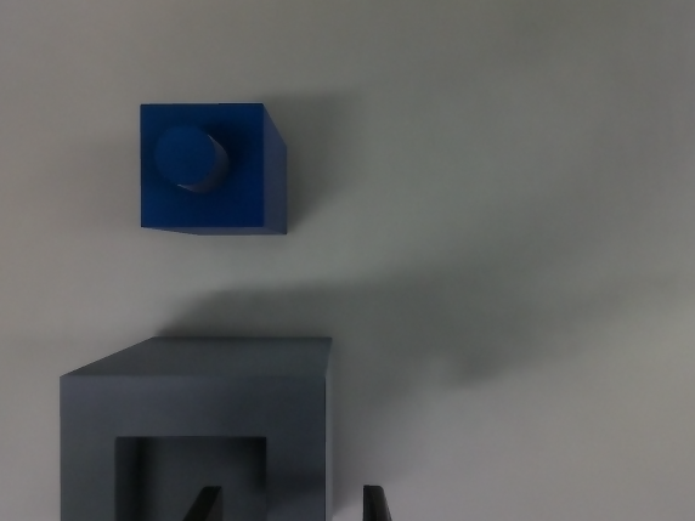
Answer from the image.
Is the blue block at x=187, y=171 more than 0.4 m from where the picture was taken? no
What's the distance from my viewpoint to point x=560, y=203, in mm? 247 mm
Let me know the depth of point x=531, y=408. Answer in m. 0.248 m
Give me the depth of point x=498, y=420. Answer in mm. 248 mm
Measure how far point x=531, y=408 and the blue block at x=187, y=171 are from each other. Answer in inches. 7.8 in
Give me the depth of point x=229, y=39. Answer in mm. 246 mm
